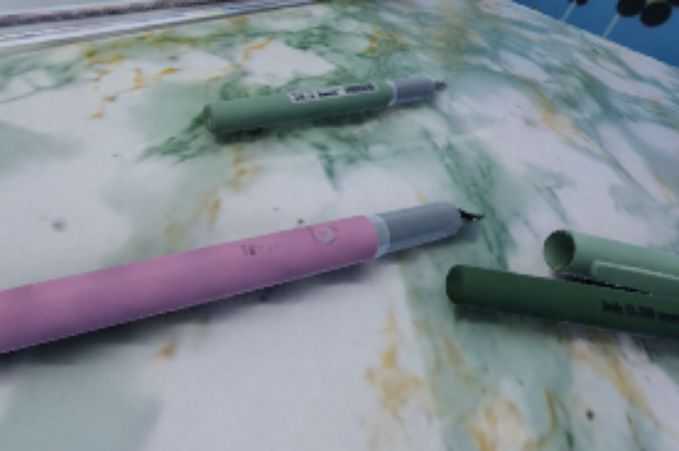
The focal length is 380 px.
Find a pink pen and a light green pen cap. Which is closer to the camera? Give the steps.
Pink pen: at (87, 300), depth ≈ 6.5 cm
Light green pen cap: at (596, 256), depth ≈ 10.7 cm
Compare the depths: 6.5 < 10.7
Closer to the camera: pink pen
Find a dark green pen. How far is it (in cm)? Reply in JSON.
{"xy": [670, 314], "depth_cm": 9.8}
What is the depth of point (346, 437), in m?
0.068
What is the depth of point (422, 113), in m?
0.174
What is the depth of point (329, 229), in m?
0.089
